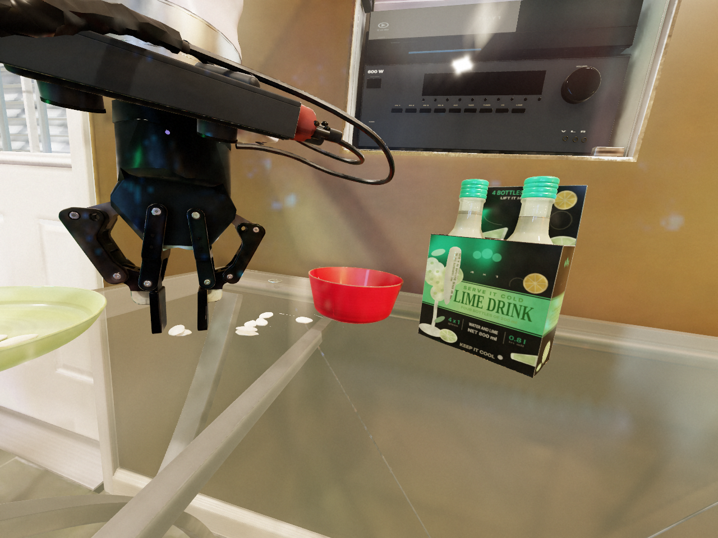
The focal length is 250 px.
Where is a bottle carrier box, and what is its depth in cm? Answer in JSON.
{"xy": [519, 314], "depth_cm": 21.5}
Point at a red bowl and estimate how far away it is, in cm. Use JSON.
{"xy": [363, 301], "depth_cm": 27.4}
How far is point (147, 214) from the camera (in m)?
0.190
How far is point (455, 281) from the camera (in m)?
0.251
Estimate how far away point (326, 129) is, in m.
0.165
